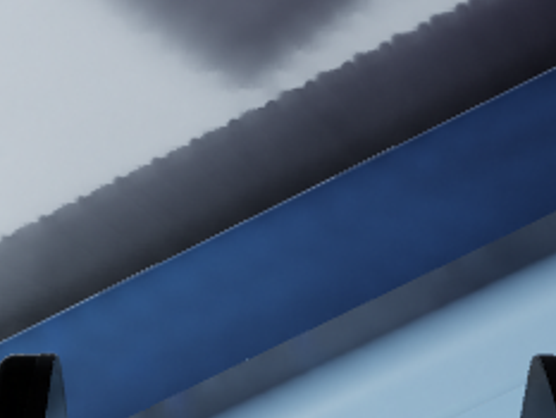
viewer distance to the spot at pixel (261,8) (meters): 0.29
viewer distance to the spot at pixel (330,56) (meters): 0.30
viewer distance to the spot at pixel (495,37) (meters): 0.30
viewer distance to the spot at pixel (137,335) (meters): 0.29
